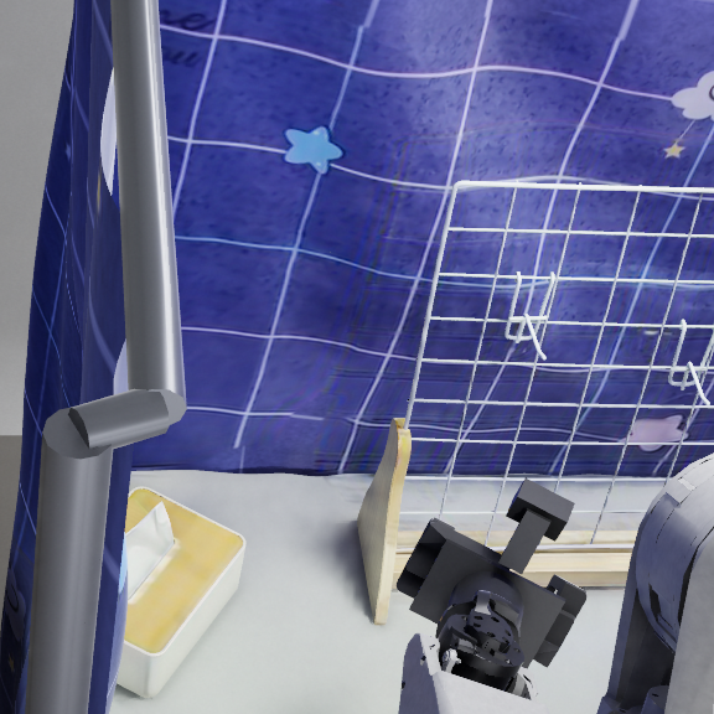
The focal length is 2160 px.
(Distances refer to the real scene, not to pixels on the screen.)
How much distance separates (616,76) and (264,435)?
0.54 m

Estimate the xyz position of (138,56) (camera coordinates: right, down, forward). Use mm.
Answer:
(-79, -109, 781)

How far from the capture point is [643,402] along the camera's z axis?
79.94 inches

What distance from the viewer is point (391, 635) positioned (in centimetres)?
196.6

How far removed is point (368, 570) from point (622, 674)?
0.87 meters

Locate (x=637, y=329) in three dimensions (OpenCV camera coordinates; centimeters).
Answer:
(25.3, -2.5, 194.5)

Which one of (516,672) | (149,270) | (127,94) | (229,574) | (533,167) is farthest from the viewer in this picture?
(229,574)

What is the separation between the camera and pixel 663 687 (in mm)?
1137

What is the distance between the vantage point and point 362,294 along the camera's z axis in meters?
1.86

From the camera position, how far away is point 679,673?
1.05 metres

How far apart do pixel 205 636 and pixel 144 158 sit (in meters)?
1.24

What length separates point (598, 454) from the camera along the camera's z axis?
2.12 metres

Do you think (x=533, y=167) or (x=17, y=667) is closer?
(x=533, y=167)

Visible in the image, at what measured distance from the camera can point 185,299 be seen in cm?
188.5

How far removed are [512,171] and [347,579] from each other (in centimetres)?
44.5

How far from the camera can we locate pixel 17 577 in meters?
1.94

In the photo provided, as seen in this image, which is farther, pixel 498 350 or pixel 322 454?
pixel 322 454
